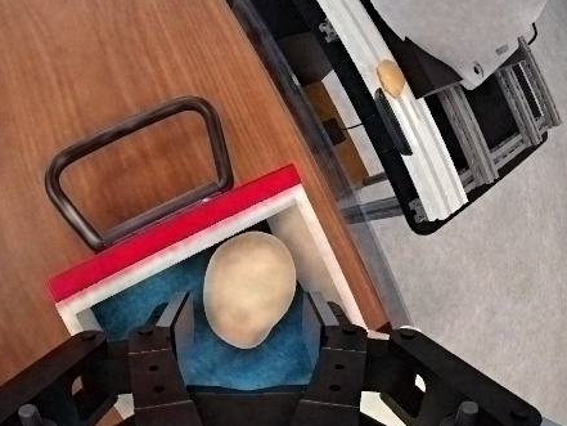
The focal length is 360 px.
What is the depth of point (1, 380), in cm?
17.0
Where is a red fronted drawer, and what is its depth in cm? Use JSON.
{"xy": [233, 214], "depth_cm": 14.1}
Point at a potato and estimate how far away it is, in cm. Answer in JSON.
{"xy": [248, 303], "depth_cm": 14.8}
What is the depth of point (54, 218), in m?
0.192
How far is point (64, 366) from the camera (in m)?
0.083
